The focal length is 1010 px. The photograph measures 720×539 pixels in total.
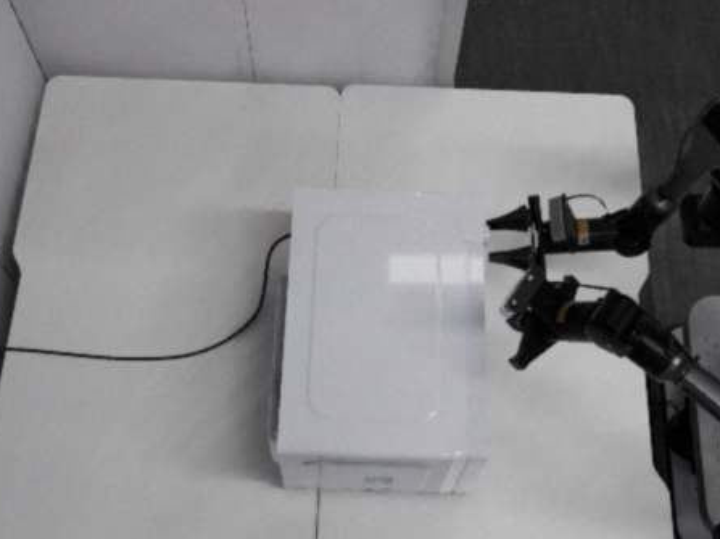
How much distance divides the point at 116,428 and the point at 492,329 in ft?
2.25

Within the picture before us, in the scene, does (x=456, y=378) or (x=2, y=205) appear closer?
(x=456, y=378)

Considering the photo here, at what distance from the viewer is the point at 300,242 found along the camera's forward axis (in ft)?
5.33

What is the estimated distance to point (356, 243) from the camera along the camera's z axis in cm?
162.1

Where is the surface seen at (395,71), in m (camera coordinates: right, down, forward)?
(0.071, -0.396, 2.017)

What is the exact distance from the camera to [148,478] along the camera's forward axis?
1.72 meters

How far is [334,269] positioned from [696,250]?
1485 millimetres

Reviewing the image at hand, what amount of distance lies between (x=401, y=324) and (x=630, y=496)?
1.707ft

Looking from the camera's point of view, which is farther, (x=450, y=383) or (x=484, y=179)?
(x=484, y=179)

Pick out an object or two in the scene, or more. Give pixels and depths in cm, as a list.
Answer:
- white microwave oven (355, 407): 151.1 cm

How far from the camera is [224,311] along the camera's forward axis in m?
1.84

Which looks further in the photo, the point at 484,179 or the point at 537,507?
the point at 484,179

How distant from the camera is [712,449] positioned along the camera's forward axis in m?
1.97

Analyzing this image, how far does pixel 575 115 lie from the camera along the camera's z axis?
6.666 ft

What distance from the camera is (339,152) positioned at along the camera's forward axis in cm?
198.6

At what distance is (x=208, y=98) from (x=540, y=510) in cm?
101.9

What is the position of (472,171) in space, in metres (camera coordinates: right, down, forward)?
(0.220, -0.192, 1.974)

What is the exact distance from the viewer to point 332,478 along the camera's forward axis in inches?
63.79
